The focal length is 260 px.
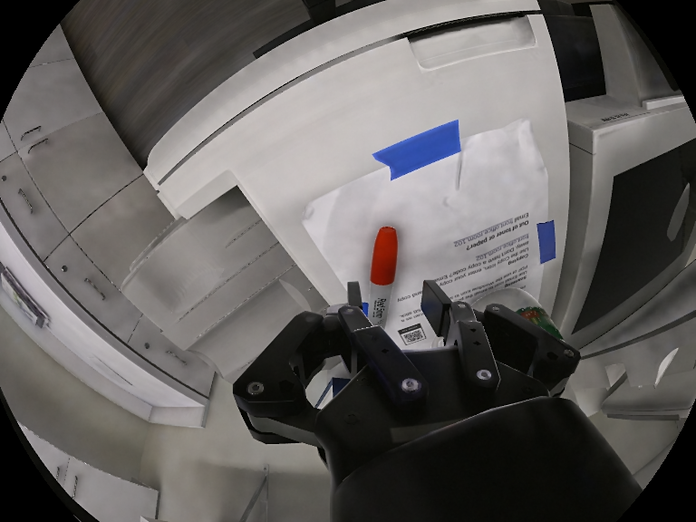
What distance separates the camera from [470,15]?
0.102 m

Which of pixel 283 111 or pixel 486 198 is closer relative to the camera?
pixel 283 111

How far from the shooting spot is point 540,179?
175 mm

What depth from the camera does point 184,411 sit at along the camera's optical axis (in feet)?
3.016

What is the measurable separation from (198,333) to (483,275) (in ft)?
1.200

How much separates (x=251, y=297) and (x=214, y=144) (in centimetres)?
21.5

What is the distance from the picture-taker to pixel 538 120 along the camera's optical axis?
0.470 ft

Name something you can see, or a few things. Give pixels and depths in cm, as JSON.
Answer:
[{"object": "drawer", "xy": [57, 227], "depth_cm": 49.4}, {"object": "cabinet door", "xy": [72, 191], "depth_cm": 57.0}]

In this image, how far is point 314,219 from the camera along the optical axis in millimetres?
198

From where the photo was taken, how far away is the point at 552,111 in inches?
5.37

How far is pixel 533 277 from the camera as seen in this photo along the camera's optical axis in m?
0.250

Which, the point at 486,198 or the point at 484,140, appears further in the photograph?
the point at 486,198

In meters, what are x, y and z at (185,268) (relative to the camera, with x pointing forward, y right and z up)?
(0.282, -0.206, -0.010)

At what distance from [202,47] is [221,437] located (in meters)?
1.638

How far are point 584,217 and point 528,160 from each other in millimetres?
110

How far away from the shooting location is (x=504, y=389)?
0.069 meters

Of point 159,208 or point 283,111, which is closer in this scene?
point 283,111

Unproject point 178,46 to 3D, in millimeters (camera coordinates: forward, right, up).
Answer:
(686, -762, 961)
